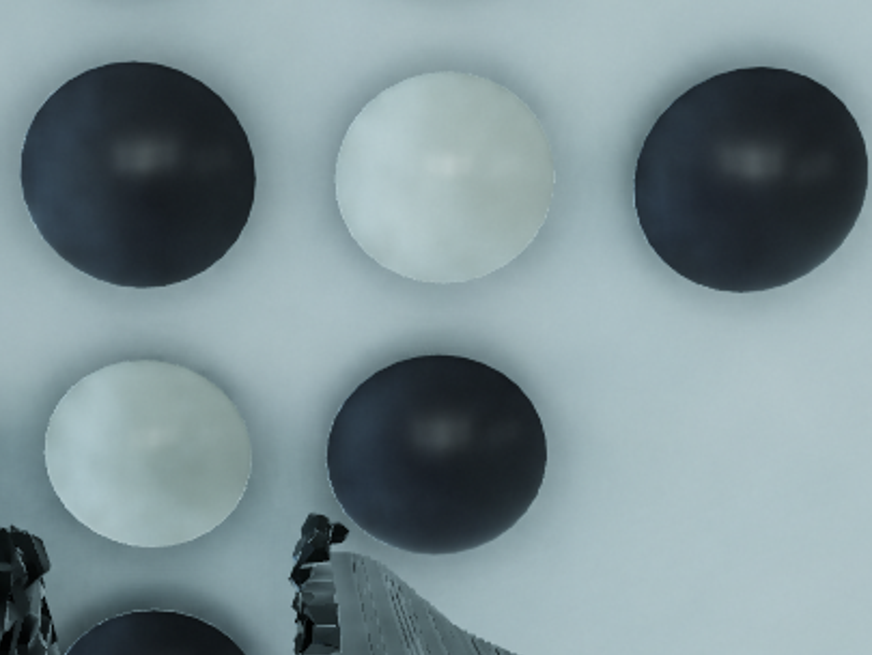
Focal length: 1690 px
[request] Report the depth value at the go stone at <132, 451>.
[reply] 14 centimetres
